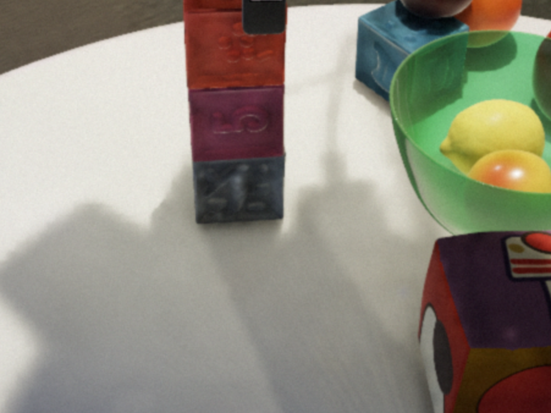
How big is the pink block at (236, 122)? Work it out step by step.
Real size ≈ 5.3 cm
Opposite edges: (189, 125), (284, 120)
Size in the image = √((284 − 189)² + (125 − 120)²) = 95 px
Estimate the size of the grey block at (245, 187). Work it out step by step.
Real size ≈ 5.3 cm
Opposite edges: (194, 190), (284, 185)
Size in the image = √((284 − 194)² + (190 − 185)²) = 90 px
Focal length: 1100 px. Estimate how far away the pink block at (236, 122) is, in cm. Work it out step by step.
Distance from the camera = focal length × real size / size in the image = 1100 × 5.3 / 95 = 61.4 cm
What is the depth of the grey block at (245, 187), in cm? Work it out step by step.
Distance from the camera = focal length × real size / size in the image = 1100 × 5.3 / 90 = 64.8 cm
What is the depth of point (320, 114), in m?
0.756
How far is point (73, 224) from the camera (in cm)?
66.3
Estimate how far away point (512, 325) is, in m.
0.516
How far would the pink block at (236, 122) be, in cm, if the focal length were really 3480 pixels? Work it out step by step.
Distance from the camera = focal length × real size / size in the image = 3480 × 5.3 / 95 = 194.1 cm
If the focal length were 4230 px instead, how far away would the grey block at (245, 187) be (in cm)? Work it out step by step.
Distance from the camera = focal length × real size / size in the image = 4230 × 5.3 / 90 = 249.1 cm
